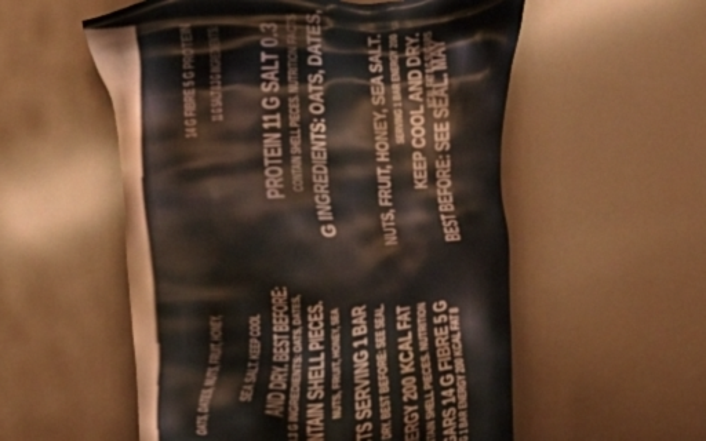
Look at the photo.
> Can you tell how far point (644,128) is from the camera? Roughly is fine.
about 11 centimeters
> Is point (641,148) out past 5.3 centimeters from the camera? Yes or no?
yes
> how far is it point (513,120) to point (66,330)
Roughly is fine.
about 8 centimeters
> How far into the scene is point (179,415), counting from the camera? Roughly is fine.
about 10 centimeters
